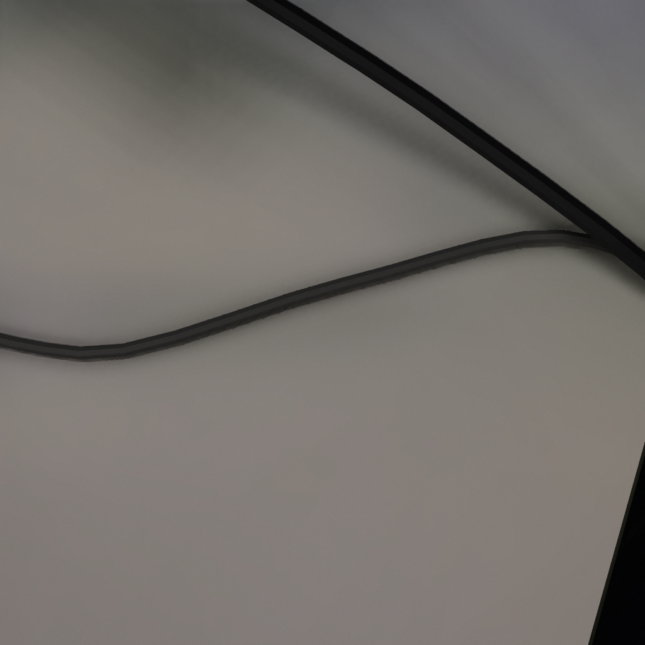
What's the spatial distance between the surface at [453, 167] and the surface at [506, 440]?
Approx. 2.9 inches
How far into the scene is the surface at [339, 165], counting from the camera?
Approx. 19.9 inches
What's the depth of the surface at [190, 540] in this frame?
Approx. 18.1 inches
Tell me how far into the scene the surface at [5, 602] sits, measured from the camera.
Approx. 17.9 inches
